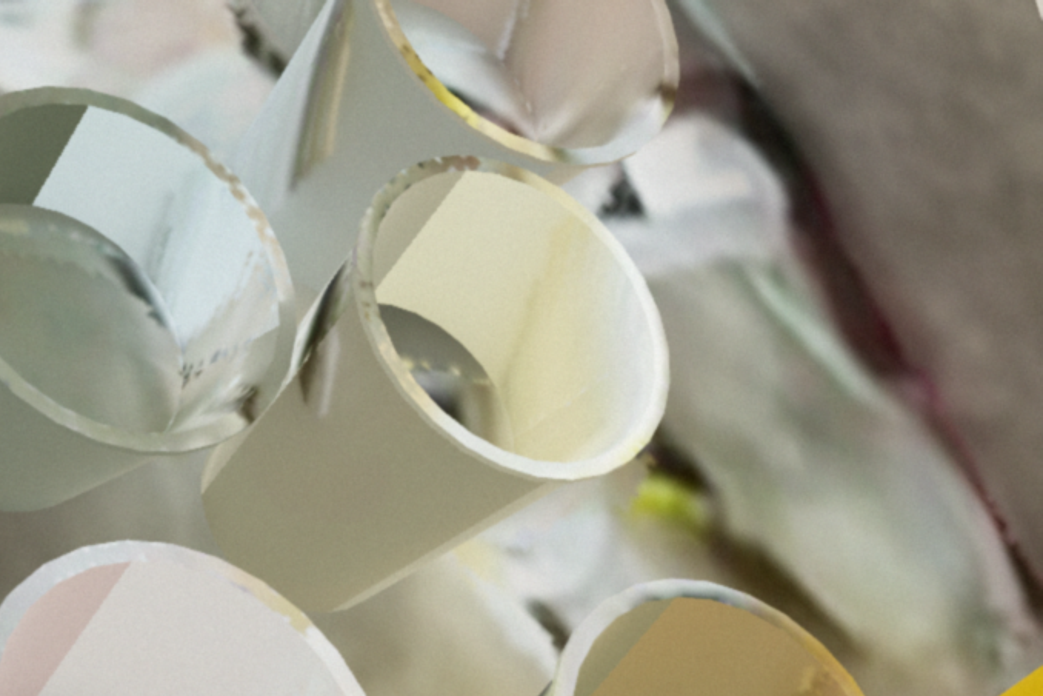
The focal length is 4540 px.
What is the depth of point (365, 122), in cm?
102.5
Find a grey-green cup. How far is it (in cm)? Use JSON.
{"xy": [65, 231], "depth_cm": 100.6}
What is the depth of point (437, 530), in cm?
98.6
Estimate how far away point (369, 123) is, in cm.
102.4
